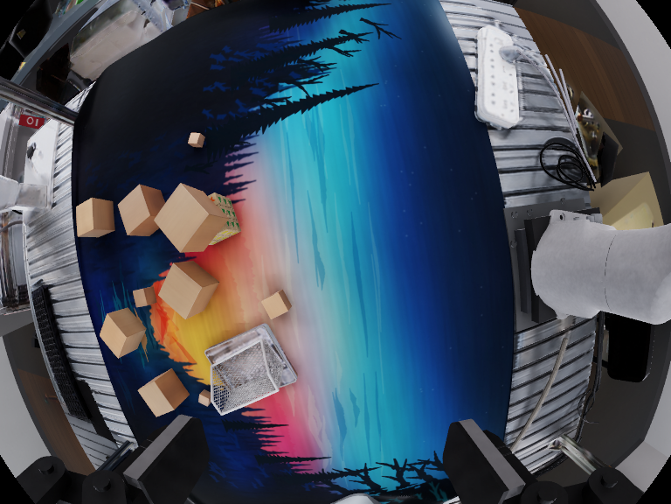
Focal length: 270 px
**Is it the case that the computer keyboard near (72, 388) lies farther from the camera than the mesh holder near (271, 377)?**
yes

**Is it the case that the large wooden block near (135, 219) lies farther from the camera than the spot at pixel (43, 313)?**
no

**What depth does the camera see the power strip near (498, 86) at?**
354 millimeters

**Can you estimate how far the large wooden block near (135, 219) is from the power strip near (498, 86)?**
647 millimeters

